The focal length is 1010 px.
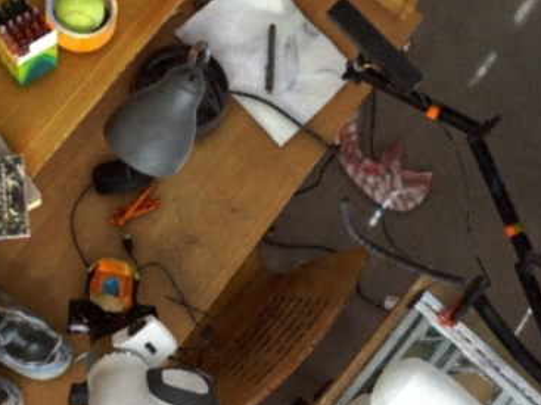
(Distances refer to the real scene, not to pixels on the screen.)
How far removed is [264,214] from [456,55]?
116.9 centimetres

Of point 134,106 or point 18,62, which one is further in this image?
point 134,106

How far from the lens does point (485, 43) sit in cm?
274.1

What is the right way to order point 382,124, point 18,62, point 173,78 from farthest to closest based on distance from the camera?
point 382,124 > point 173,78 > point 18,62

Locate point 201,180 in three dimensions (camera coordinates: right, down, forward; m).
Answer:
(-0.120, -0.038, 1.742)

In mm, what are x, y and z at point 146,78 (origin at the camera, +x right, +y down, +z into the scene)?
(-209, -209, 1690)

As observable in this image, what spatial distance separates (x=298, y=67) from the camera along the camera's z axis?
182.1 centimetres

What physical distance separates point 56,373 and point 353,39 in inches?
27.38

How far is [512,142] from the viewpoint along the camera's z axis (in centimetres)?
269.4

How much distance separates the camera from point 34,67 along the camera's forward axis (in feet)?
4.079

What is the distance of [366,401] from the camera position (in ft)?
5.187

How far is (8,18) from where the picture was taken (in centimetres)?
122.3

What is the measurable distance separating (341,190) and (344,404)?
1.010 metres

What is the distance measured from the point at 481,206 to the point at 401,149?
0.258m

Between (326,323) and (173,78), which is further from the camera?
(326,323)

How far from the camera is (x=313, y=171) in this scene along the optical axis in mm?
2561

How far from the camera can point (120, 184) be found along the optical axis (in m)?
1.683
